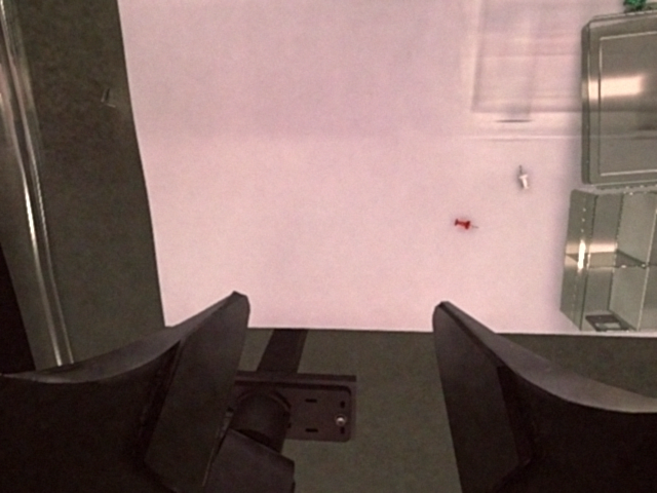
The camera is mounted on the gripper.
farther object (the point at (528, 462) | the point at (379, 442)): The point at (379, 442)
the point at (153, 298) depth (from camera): 1138 millimetres
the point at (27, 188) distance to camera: 1047 millimetres
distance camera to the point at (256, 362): 1174 millimetres
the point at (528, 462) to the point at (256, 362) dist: 1170 millimetres
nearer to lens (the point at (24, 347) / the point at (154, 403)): The point at (154, 403)
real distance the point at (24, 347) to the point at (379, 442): 1102 millimetres
